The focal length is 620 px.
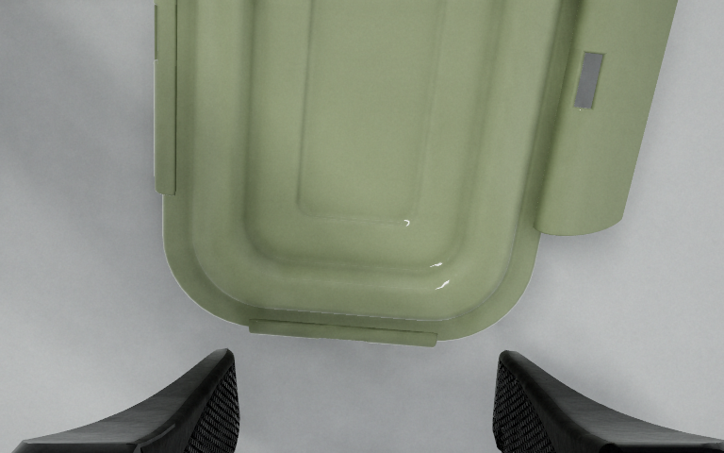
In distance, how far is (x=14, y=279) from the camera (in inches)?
8.66

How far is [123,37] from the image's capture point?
194 millimetres

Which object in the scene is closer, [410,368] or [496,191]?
[496,191]

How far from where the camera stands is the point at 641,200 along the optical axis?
0.22m

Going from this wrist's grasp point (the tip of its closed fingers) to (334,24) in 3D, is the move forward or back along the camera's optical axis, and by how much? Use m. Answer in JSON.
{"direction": "back", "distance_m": 0.020}

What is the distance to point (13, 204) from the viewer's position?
0.692 ft

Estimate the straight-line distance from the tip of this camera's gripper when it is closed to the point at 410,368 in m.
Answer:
0.07

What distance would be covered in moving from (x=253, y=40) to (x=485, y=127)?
6.0cm

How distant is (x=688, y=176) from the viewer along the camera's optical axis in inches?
8.47

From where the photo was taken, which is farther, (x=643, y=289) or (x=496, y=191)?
(x=643, y=289)

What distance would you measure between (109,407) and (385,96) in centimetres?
16.7

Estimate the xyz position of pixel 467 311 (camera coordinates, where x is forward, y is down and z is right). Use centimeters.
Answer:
(16.9, 2.3, 2.9)

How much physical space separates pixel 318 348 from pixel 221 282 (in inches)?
3.13

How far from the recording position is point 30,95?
0.653ft

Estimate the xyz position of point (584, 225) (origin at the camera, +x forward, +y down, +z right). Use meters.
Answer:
(0.161, 0.000, 0.058)

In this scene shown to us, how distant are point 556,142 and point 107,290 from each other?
0.528 feet

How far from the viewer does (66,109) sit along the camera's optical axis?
7.91 inches

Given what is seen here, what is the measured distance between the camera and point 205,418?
136mm

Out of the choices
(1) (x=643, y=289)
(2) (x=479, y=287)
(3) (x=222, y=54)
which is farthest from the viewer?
(1) (x=643, y=289)

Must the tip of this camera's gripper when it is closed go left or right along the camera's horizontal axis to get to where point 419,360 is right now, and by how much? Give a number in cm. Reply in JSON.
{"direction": "right", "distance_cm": 2.1}

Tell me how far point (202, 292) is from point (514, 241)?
8.5 centimetres

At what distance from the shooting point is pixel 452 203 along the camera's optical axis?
16.3cm

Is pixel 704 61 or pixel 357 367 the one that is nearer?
pixel 704 61

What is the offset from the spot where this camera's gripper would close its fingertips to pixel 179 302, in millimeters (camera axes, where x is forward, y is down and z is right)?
(56, -17, -67)

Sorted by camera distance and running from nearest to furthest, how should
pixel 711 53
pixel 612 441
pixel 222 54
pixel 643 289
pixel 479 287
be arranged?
pixel 612 441 → pixel 222 54 → pixel 479 287 → pixel 711 53 → pixel 643 289

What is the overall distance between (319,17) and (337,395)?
0.15 meters

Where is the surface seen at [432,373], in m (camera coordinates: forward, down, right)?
(0.238, 0.056, 0.027)
